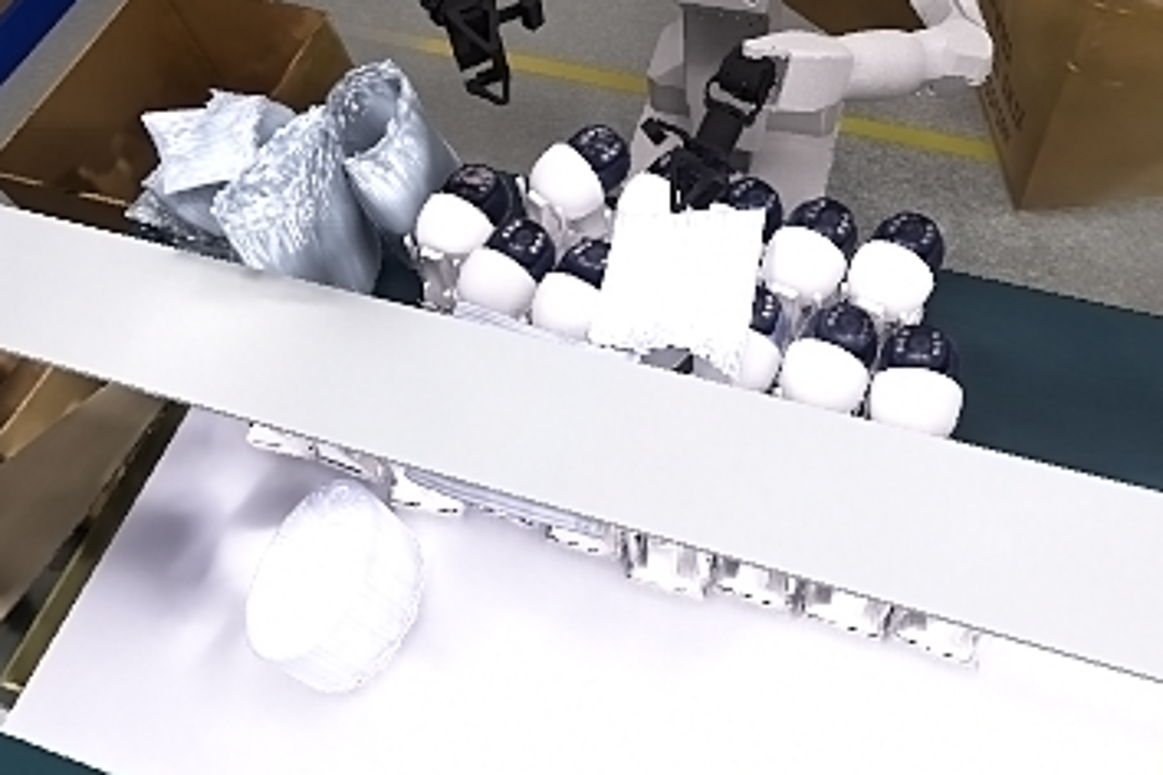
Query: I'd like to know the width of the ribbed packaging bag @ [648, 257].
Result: ~0.20 meters
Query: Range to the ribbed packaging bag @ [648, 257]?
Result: ~1.27 meters
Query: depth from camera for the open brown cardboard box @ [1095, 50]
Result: ~1.99 meters
